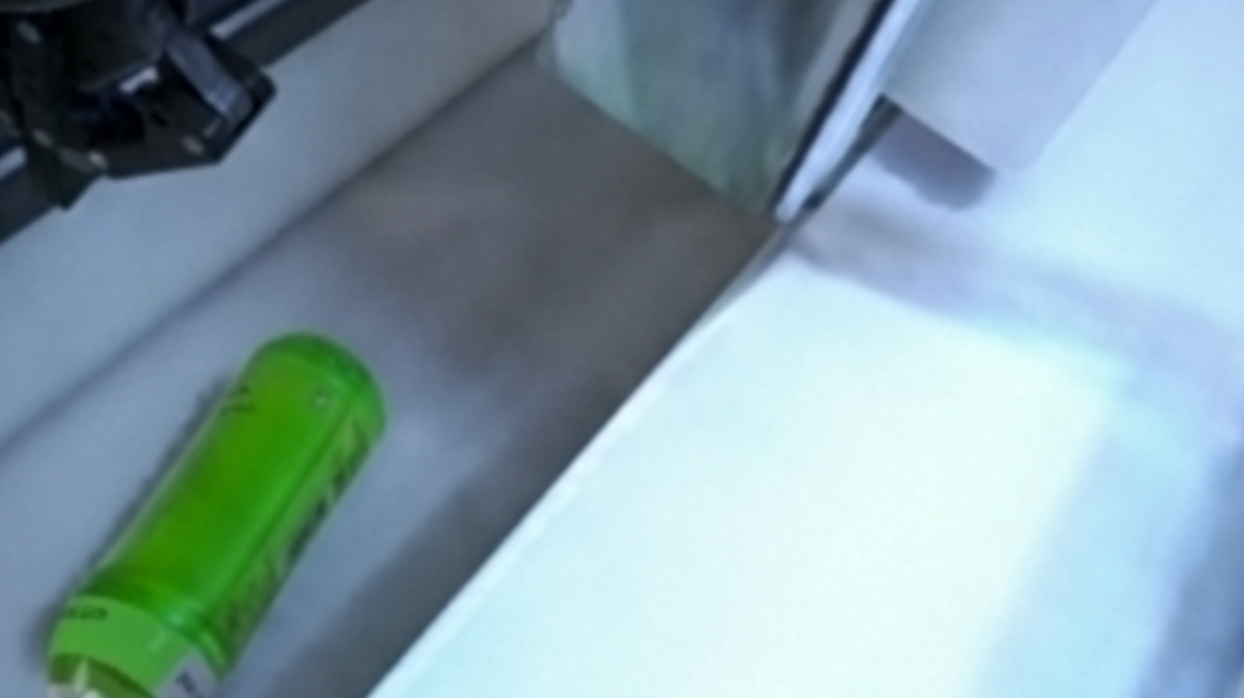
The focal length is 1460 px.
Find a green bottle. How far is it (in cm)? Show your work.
Pixel: (171, 568)
Endpoints: (149, 497), (279, 594)
Apparent span = √((279 - 149)² + (594 - 497)²) = 162 px
Physical span ≈ 6.2 cm
Distance = focal length · physical span / apparent span = 1460 · 6.2 / 162 = 55.9 cm
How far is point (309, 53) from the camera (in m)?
0.626
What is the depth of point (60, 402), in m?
0.627
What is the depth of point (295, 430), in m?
0.578
